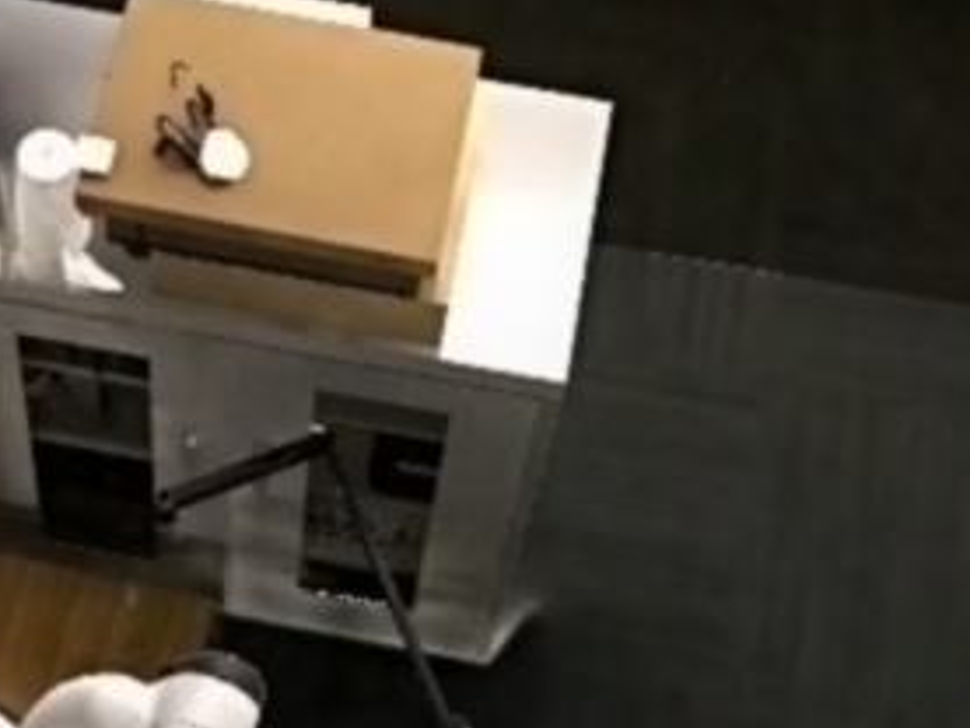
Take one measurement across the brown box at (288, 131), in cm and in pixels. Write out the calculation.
Actual span ≈ 46.8 cm
Edge pixels: (101, 95), (458, 164)
Span in the image = √((458 − 101)² + (164 − 95)²) = 364 px
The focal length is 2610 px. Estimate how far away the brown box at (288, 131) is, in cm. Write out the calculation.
Depth = focal length × actual span ÷ span in the image = 2610 × 46.8 ÷ 364 = 335.6 cm
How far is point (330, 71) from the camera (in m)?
3.391
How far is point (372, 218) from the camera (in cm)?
329.7
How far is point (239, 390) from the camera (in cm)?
371.9
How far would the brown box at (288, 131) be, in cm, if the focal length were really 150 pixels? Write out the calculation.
Depth = focal length × actual span ÷ span in the image = 150 × 46.8 ÷ 364 = 19.3 cm
